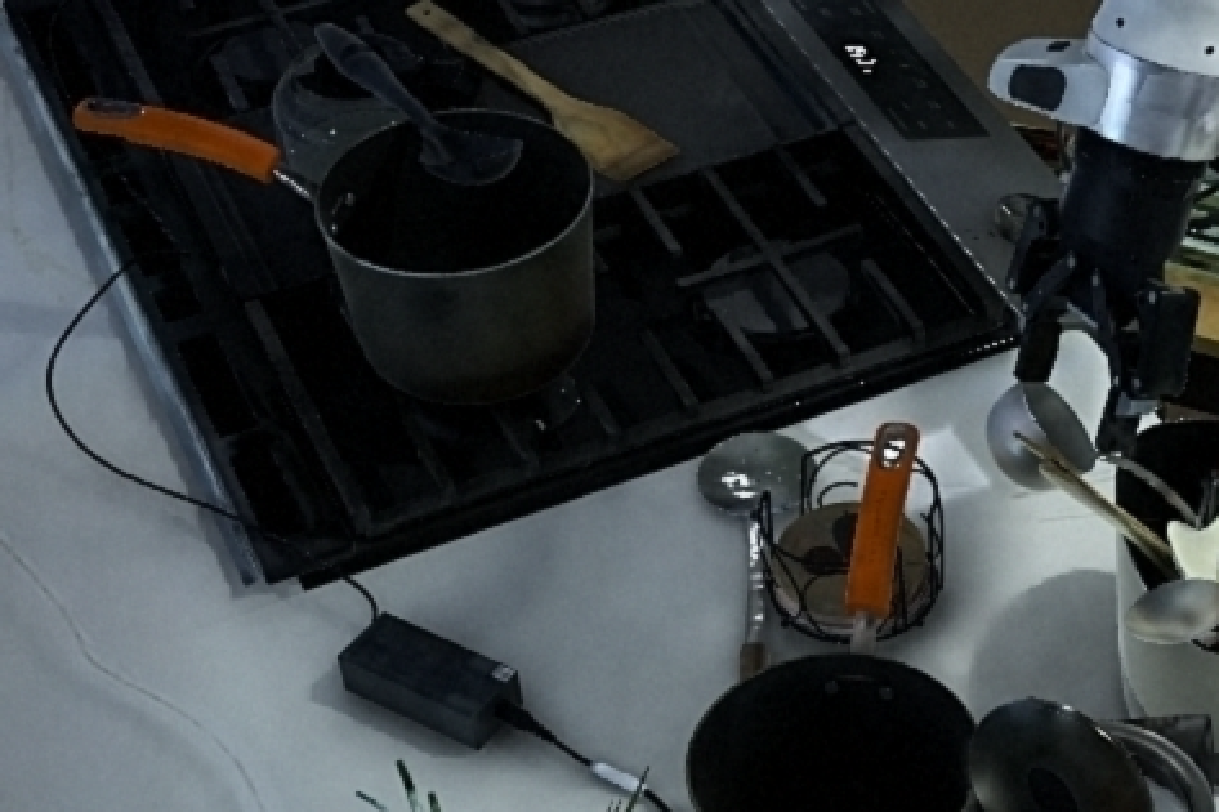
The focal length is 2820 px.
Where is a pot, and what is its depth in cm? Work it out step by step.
Position in the image: (805, 751)
Endpoints: (693, 734), (943, 685)
Span in the image = √((943 − 693)² + (734 − 685)²) = 255 px
Real span ≈ 14.9 cm
Depth = focal length × real span / span in the image = 2820 × 14.9 / 255 = 164.8 cm
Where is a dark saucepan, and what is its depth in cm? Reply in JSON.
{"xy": [462, 295], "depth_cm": 187.1}
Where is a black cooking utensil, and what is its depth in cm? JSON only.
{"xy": [496, 161], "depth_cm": 184.5}
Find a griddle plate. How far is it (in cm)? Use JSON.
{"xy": [735, 73], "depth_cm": 226.7}
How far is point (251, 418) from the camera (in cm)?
198.3
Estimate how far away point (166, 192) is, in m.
2.162
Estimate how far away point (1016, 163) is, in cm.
224.2
